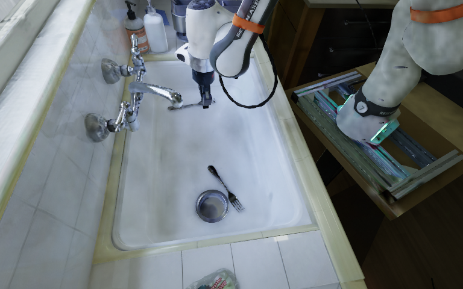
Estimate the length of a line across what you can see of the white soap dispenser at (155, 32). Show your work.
True size ≈ 6.8 cm
Edges: (147, 34), (165, 31)
Size in the image = √((165 − 147)² + (34 − 31)²) = 18 px
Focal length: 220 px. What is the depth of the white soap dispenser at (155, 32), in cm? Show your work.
Distance from the camera = focal length × true size / size in the image = 220 × 6.8 / 18 = 83.1 cm
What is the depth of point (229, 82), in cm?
100.9
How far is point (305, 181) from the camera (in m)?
0.603
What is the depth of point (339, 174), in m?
1.693
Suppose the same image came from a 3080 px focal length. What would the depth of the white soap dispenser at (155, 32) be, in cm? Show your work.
Distance from the camera = focal length × true size / size in the image = 3080 × 6.8 / 18 = 1163.6 cm
